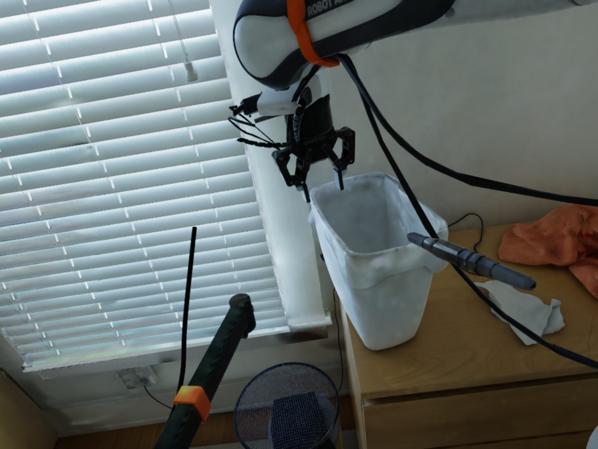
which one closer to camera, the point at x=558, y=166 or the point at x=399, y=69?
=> the point at x=399, y=69
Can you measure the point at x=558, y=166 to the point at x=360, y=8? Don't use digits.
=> one hundred two centimetres
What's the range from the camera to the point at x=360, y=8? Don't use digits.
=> thirty-one centimetres
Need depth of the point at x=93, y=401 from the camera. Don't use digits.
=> one hundred fifty centimetres
